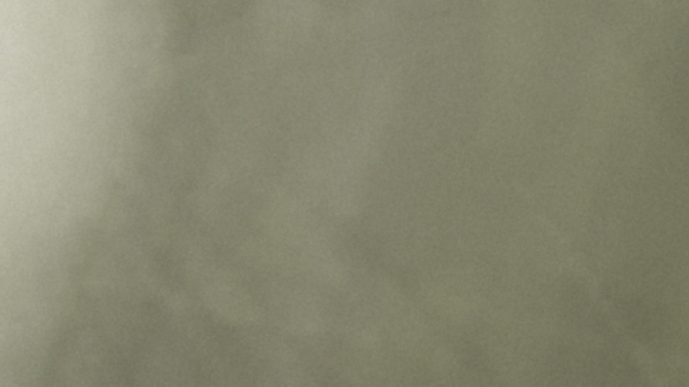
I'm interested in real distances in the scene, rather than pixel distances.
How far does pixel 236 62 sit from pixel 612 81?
2.57 inches

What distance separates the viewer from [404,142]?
272mm

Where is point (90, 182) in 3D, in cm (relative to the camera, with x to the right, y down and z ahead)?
(-4.3, -0.2, 27.5)

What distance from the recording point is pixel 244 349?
0.881 ft

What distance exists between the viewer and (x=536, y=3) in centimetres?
27.4

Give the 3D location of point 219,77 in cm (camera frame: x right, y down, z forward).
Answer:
(-2.2, -2.0, 27.6)

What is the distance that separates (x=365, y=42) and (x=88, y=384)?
0.07m

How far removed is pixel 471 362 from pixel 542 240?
2.4 centimetres

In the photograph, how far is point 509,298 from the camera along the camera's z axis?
0.27m

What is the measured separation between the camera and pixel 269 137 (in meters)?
0.27

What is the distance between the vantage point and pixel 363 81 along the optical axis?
0.899 feet

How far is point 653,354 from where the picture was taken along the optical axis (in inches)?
10.37

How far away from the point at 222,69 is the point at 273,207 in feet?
0.09

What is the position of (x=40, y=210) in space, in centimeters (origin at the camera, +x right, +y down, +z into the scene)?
(-5.2, 0.3, 27.5)

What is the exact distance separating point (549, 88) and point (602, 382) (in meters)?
0.05

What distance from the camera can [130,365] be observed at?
0.27 m

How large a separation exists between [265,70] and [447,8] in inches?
1.31

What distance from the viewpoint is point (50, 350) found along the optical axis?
0.27 m
